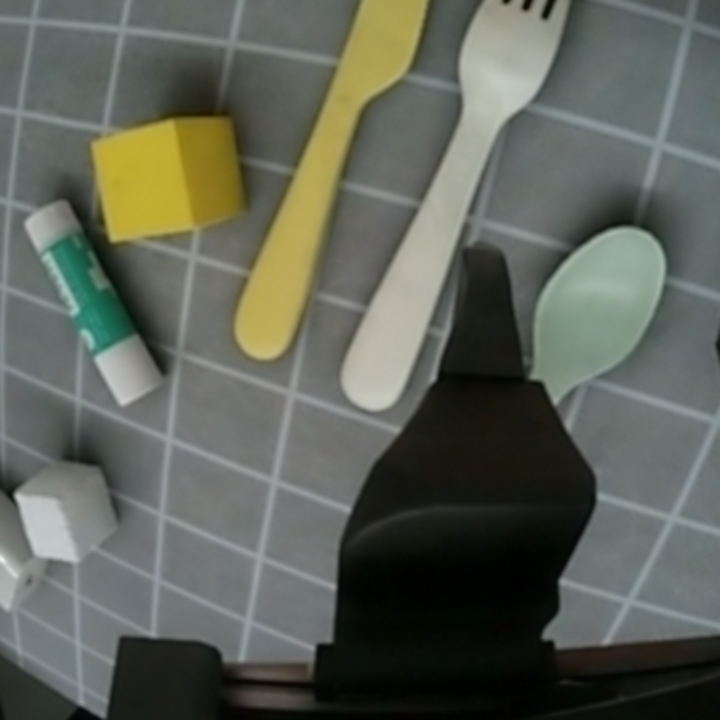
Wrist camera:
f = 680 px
- From this photo, how wide is the yellow cube at <186, 176>?
- Roughly 34 mm
- What distance is there between the yellow knife at <286, 247> and the green spoon at <615, 262>?
- Roughly 104 mm
